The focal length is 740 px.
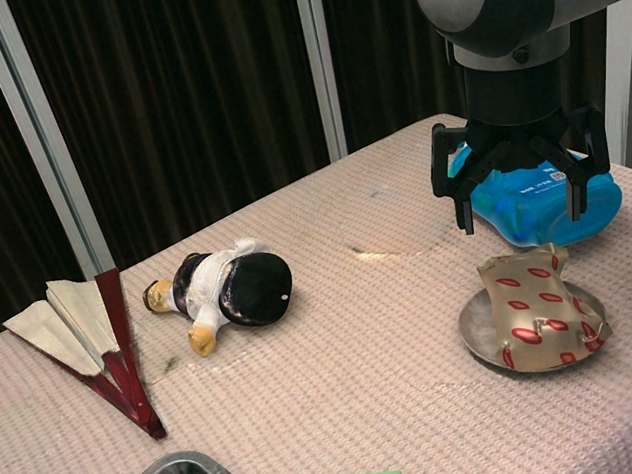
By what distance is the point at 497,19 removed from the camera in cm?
40.4

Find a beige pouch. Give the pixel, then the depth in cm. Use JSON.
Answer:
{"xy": [519, 284], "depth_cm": 68.5}

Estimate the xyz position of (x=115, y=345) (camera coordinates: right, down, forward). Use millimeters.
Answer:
(-216, 117, 802)

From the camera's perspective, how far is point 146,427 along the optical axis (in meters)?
0.686

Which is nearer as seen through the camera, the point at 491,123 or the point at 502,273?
the point at 491,123

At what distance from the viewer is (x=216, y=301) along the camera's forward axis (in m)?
0.803

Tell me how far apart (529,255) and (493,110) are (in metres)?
0.212

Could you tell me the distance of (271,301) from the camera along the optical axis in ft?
2.576

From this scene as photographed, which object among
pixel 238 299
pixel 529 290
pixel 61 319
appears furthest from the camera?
pixel 61 319

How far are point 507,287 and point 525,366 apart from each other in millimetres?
78

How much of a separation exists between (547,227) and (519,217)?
32mm

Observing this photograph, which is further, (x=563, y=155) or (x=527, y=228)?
(x=527, y=228)

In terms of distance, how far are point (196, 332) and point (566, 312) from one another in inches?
14.58

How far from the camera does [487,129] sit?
606mm

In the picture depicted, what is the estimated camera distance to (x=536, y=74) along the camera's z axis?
0.554 metres

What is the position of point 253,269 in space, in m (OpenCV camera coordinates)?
(-0.067, 0.034, 0.786)

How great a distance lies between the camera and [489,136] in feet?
2.000

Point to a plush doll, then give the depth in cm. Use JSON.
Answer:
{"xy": [246, 283], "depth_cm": 77.7}

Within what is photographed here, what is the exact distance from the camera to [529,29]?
410 millimetres
